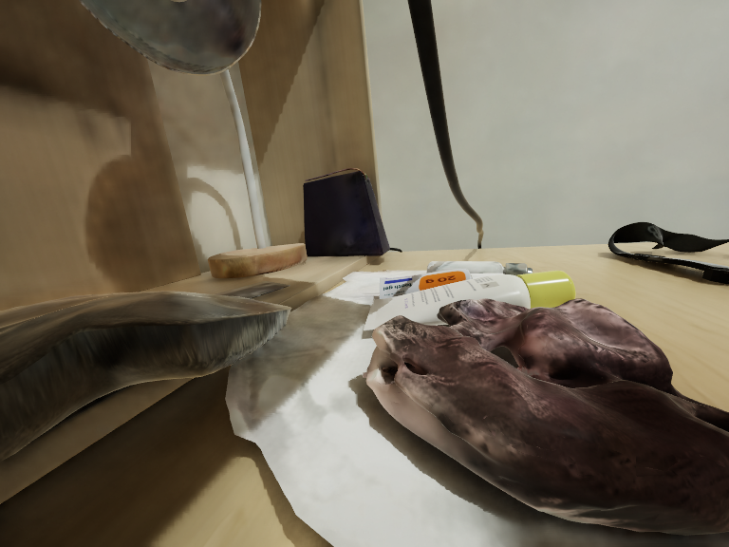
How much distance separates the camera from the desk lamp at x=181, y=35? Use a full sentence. The desk lamp at x=181, y=35 has a depth from the camera of 23.1cm.
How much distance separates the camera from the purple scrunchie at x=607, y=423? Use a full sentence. The purple scrunchie at x=607, y=423 has a depth from the camera of 5.3cm.
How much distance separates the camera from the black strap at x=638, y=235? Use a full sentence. The black strap at x=638, y=235 has a depth from the camera of 29.0cm.
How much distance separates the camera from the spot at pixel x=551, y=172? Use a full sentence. The spot at pixel x=551, y=172 has a depth from the camera of 97.4cm.
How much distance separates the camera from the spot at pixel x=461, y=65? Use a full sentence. The spot at pixel x=461, y=65 has a depth from the camera of 98.6cm.
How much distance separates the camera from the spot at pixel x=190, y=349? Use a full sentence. The spot at pixel x=190, y=349 has a depth from the camera of 9.0cm.
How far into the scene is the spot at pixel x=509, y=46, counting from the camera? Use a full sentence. The range from the camera to the spot at pixel x=509, y=46 is 92.6cm.
